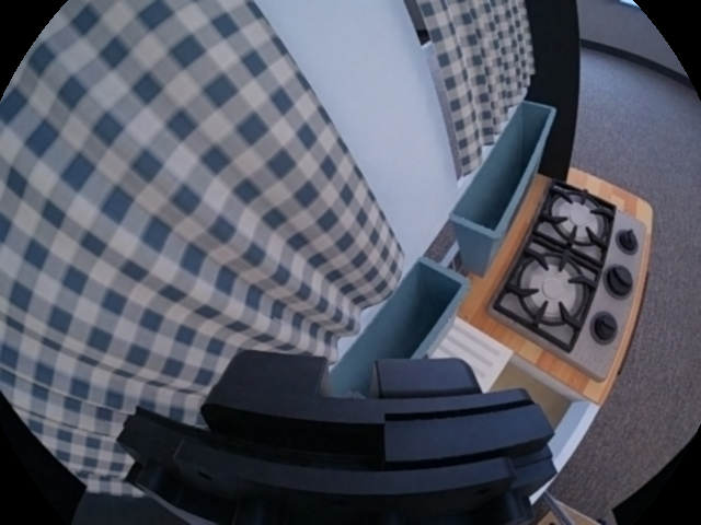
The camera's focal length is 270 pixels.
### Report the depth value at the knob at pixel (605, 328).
0.228m, roughly.

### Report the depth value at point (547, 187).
0.376m, roughly.

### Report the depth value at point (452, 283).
0.218m, roughly.

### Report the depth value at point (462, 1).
0.107m, roughly.

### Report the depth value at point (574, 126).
0.271m, roughly.

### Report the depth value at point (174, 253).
0.081m, roughly.

